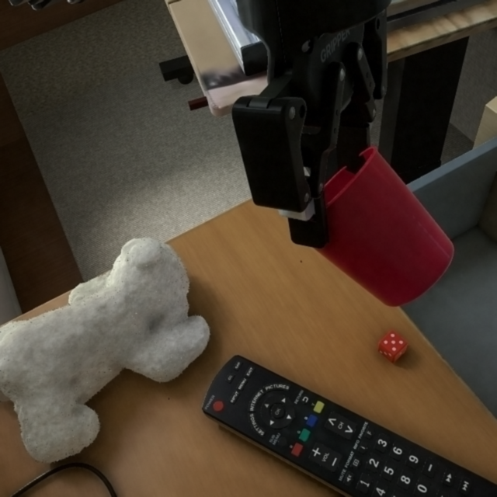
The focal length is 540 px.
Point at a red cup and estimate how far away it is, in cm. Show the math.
Position in the image: (390, 227)
Opposite edges: (337, 267), (419, 201)
Size in the image = sqrt((419 - 337)^2 + (267 - 201)^2) = 105 px
Physical size: about 6.2 cm
Depth = focal length * physical size / size in the image = 540 * 6.2 / 105 = 31.9 cm
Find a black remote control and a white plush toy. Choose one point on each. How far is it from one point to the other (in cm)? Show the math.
Black remote control: pixel (374, 450), depth: about 35.1 cm
White plush toy: pixel (83, 359), depth: about 37.4 cm
Difference in the image plane: about 20.3 cm
Depth difference = 37.4 - 35.1 = 2.3 cm
Straight-line distance = sqrt(difference in the image plane^2 + depth difference^2) = sqrt(20.3^2 + 2.3^2) = 20.4 cm
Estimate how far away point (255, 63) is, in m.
0.66
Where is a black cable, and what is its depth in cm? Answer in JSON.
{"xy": [53, 470], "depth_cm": 38.7}
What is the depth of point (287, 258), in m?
0.47
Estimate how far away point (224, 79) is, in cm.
67.9
